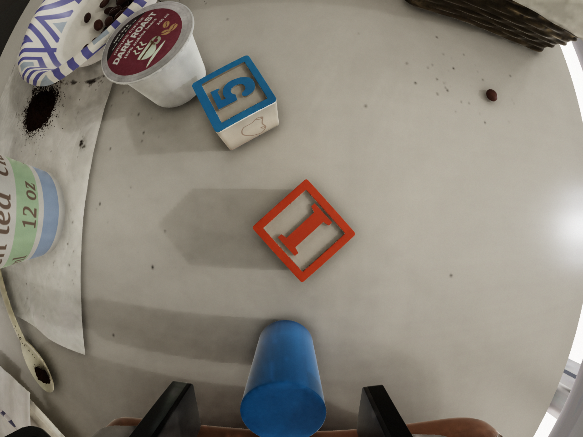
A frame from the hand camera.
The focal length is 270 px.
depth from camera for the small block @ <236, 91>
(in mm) That's 107 millimetres.
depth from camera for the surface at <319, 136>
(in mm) That's 135 millimetres.
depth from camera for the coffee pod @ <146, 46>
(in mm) That's 90 millimetres.
